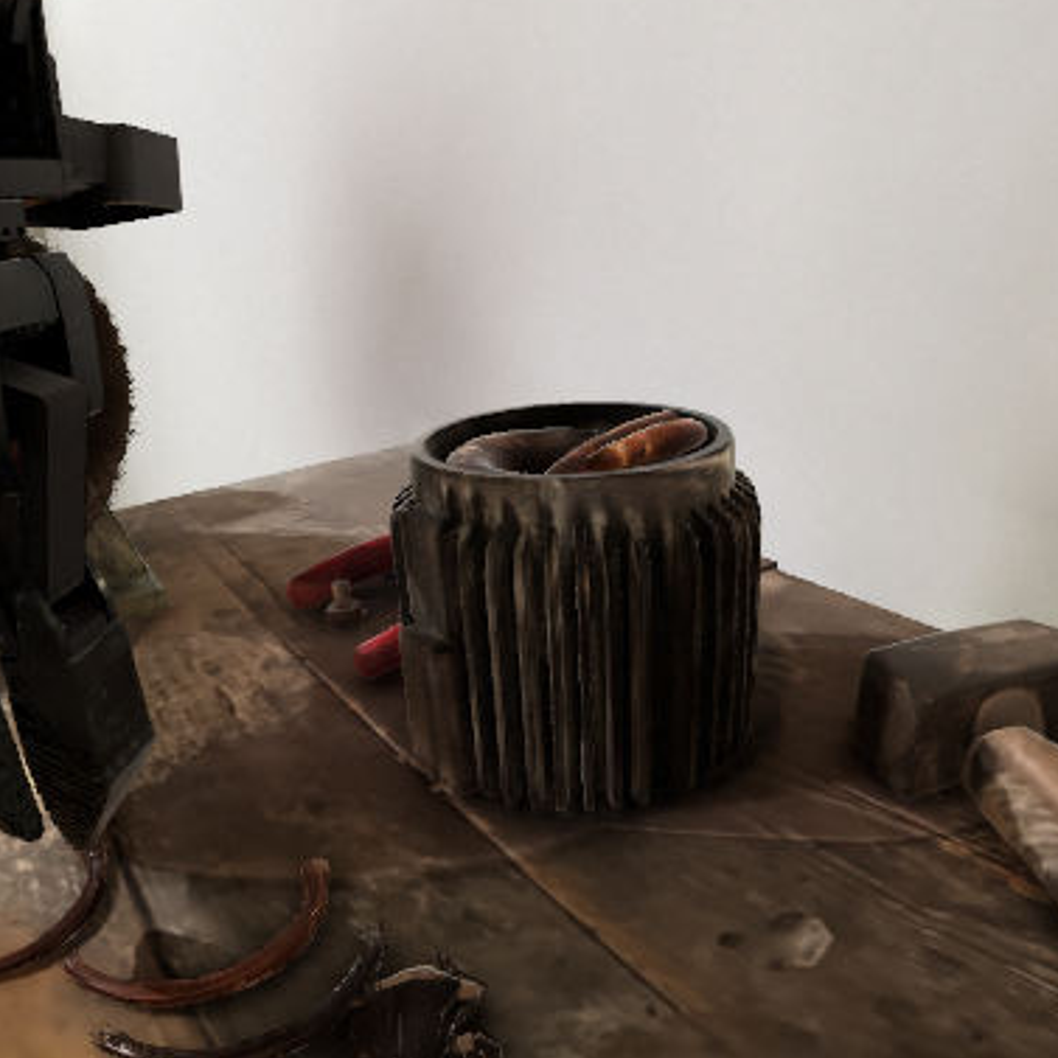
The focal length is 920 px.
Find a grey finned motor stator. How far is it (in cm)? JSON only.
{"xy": [579, 655], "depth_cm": 29.2}
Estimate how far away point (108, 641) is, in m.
0.228
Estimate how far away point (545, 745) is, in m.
0.306
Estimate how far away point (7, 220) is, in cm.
20.9
